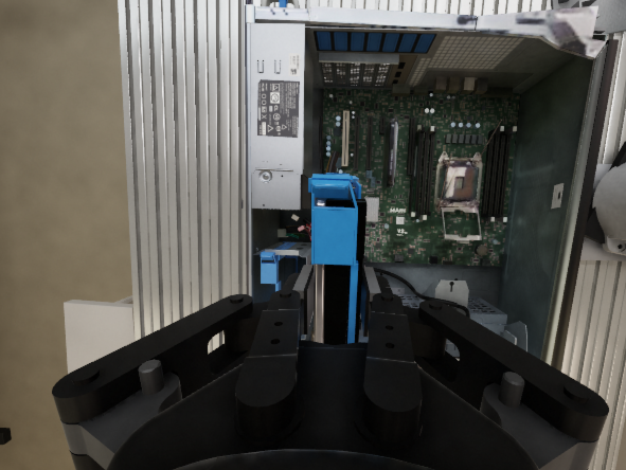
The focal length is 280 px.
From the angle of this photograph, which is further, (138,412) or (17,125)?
(17,125)

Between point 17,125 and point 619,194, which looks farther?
point 17,125

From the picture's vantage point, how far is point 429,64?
0.38 m

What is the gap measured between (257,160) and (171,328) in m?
0.28

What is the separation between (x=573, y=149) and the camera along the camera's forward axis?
0.32m

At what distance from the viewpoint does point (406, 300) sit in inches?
18.20

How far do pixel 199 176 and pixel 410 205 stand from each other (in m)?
0.39

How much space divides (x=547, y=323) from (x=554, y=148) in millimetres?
236

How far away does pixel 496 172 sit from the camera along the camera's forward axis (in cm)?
44.7

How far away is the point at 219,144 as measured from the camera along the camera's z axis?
1.786 feet

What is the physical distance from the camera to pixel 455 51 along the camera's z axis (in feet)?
1.14

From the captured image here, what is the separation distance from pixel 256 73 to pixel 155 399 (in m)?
0.35

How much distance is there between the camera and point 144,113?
0.55 m

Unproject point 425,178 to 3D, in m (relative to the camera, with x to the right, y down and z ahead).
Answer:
(0.196, -0.095, 0.457)

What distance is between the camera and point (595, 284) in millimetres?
465

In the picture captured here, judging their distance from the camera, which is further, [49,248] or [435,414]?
[49,248]

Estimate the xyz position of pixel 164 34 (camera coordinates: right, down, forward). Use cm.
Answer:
(-24.8, -34.5, 53.0)

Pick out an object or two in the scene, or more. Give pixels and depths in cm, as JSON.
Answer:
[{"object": "blue drive caddy", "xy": [331, 242], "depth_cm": 12.7}]
